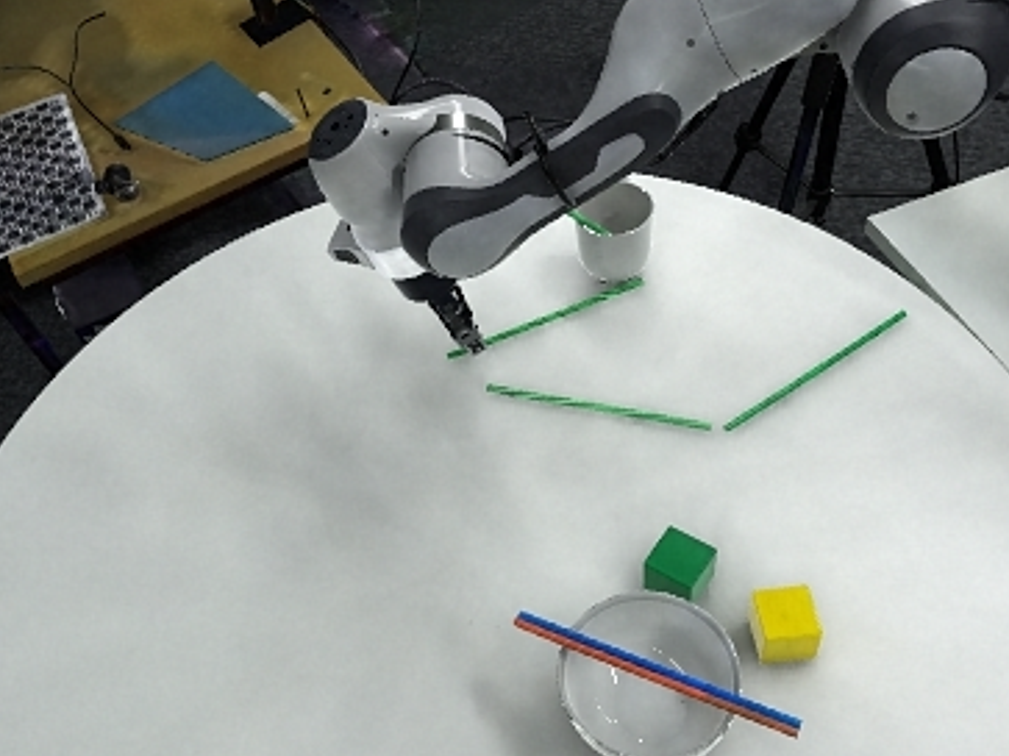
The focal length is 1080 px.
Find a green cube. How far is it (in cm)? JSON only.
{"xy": [687, 565], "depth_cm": 100.0}
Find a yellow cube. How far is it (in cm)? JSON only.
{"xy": [776, 612], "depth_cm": 95.6}
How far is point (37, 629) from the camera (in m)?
1.141
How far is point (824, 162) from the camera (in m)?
1.499
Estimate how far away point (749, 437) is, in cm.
113.0
